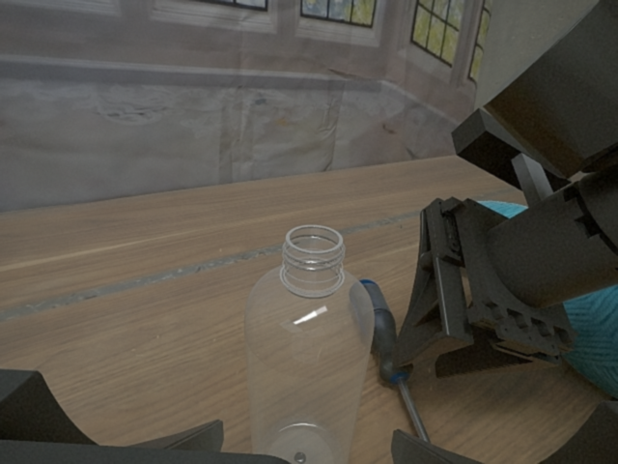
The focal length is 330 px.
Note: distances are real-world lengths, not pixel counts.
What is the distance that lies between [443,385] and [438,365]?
0.88 inches

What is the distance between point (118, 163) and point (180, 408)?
450 millimetres

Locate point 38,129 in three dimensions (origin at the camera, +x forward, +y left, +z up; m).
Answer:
(0.483, 0.395, 0.150)

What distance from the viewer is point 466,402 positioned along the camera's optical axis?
10.44 inches

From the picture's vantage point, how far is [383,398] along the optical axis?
26.5 cm

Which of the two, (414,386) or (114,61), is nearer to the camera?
(414,386)

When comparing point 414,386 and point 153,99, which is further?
point 153,99

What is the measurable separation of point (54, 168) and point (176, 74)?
0.241 m

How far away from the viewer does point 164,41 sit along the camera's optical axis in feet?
1.639

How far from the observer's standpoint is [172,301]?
1.162 feet

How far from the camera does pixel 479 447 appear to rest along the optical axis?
23.5 centimetres

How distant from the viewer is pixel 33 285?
365 mm

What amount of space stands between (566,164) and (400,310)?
237 mm

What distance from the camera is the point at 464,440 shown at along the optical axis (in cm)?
23.9

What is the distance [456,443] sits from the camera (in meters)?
0.236

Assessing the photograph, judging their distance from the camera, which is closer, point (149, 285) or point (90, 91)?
point (149, 285)

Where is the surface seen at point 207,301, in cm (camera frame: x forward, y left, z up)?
(35.7, 11.0, -7.4)

